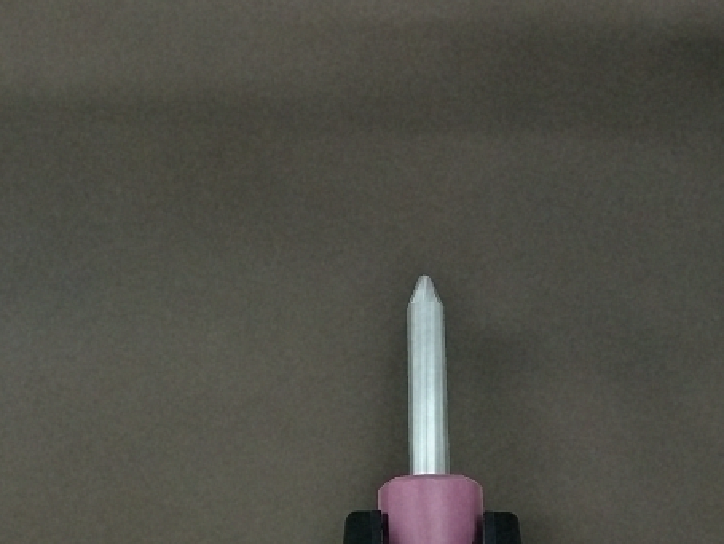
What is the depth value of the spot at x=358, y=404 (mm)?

186

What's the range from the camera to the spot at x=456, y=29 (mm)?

207

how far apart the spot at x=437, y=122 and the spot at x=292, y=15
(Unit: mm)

49

